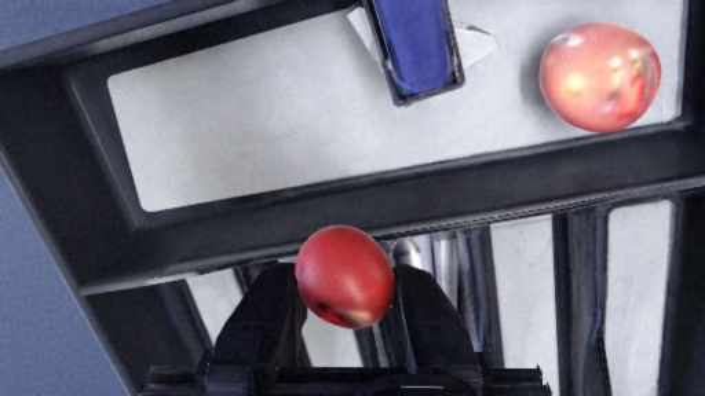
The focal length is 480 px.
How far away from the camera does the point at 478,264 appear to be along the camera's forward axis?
0.861 feet

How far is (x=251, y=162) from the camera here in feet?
0.781

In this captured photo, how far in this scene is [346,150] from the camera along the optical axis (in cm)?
23.5

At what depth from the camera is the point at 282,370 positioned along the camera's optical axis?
0.406ft

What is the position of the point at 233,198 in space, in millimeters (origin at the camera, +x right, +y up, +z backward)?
(-61, 0, -247)

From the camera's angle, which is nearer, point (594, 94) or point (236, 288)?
point (594, 94)

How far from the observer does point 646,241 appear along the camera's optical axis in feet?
0.836

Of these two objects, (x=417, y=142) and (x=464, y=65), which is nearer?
(x=464, y=65)

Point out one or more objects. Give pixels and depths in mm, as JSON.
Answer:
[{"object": "red toy tomato", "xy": [591, 92], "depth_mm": 182}, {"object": "red toy apple", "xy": [331, 290], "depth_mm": 139}]

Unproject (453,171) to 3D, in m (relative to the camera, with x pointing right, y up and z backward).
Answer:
(0.050, 0.013, -0.237)

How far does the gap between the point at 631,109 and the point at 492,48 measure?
0.058 m

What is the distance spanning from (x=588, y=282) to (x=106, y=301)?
0.785ft

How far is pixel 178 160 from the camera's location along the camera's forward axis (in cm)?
23.8

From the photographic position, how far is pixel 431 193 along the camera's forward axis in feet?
0.728

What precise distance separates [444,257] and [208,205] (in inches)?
4.94

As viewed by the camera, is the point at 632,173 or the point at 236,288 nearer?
the point at 632,173

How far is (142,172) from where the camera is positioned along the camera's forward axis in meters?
0.241

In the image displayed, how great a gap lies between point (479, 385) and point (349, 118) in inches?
5.76
